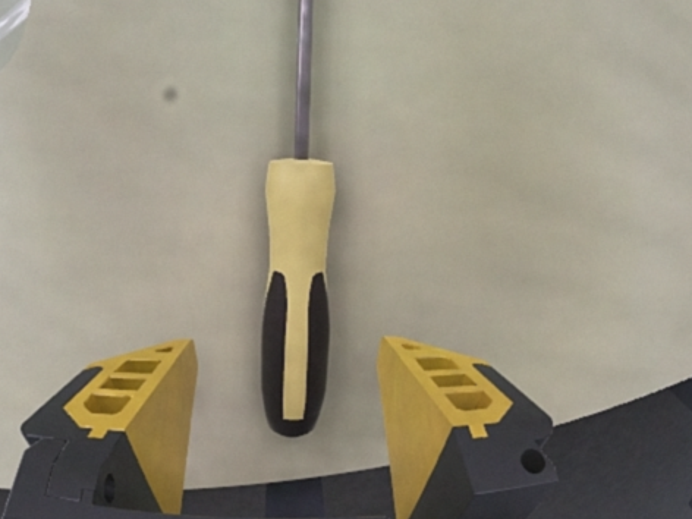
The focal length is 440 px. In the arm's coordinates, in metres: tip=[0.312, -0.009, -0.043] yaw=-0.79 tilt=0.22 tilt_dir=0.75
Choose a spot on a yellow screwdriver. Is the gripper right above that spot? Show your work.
Yellow screwdriver: at (288, 305)
Where the gripper would land: (288, 346)
Error right in the image ≈ -0.001 m
Error up in the image ≈ 0.015 m
Image right, in the arm's axes = (cos(yaw), sin(yaw)) = (cos(-0.79), sin(-0.79)) = (0.704, -0.710)
Image up, in the arm's axes = (-sin(yaw), cos(yaw)) = (0.710, 0.704)
Move = error right * image right + error up * image up = -0.001 * (0.704, -0.710) + 0.015 * (0.710, 0.704) = (0.010, 0.011) m
Goal = tip + move = (0.312, -0.009) + (0.010, 0.011) = (0.322, 0.002) m
Length of the move = sqrt(0.010^2 + 0.011^2) = 0.015 m
Lined up (within 0.02 m)? 0.015 < 0.02, so yes
